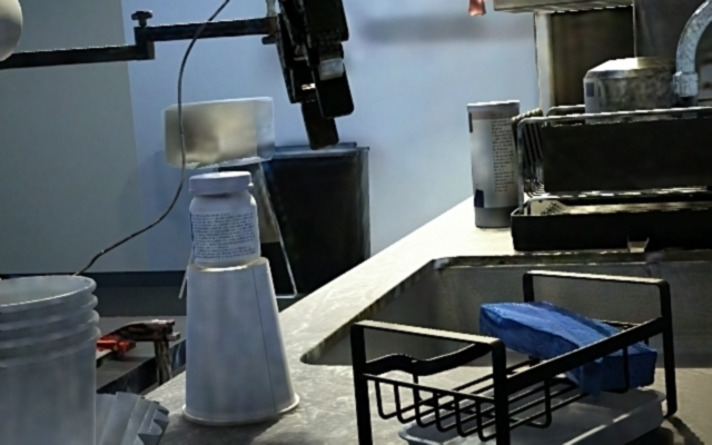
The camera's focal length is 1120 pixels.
Could you work out the distance between the black dish rack near (640, 220) and the white pill bottle near (230, 240)? In centimeters, please. Tell me briefly. Answer: Estimated: 72 cm.
Quick one: the black sponge holder near (523, 381) or the tap spout near (690, 88), which is farther out from the camera? Answer in a sentence. Answer: The tap spout is farther.
Let me know the depth of the black dish rack near (640, 220). In centimeters, please. Tell me briefly. Answer: Around 137 cm.
Check if the spot at pixel (709, 388) is closer to camera than the spot at pixel (445, 268). Answer: yep
Depth of the white pill bottle near (230, 240) from the viewer? In centimeters, please. Tell me briefly. Answer: Around 80 cm.
